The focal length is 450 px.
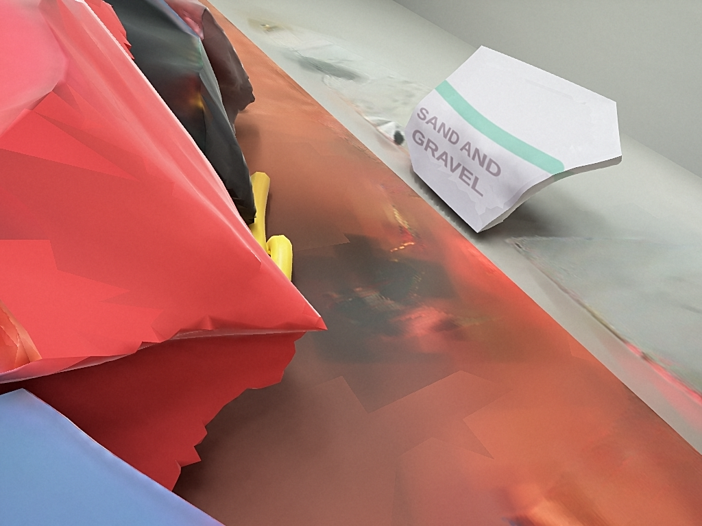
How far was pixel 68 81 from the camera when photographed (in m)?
0.103

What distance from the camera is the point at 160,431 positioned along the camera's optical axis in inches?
5.74

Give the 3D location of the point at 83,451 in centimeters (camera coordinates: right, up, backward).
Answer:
(-5.6, -3.9, -9.3)

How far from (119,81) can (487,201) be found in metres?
0.828

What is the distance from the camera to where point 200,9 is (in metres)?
0.269

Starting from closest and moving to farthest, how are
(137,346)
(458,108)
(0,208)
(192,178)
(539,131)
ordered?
(0,208) < (137,346) < (192,178) < (539,131) < (458,108)

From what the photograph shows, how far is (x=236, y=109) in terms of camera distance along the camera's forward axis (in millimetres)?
373

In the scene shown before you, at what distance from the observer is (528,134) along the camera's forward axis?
860 millimetres

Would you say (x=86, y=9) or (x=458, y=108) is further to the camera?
(x=458, y=108)

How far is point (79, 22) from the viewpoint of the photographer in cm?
11.9

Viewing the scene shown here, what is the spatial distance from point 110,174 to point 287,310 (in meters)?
0.075

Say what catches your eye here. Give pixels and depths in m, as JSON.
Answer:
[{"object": "white sack", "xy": [495, 140], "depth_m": 0.866}]

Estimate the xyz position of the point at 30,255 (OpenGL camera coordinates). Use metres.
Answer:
(-0.069, 0.002, -0.096)

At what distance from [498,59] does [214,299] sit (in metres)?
1.102

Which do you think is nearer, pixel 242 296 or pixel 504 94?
pixel 242 296

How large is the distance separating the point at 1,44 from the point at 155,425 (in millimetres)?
112

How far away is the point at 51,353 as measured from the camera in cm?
9.6

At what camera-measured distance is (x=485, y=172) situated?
873 millimetres
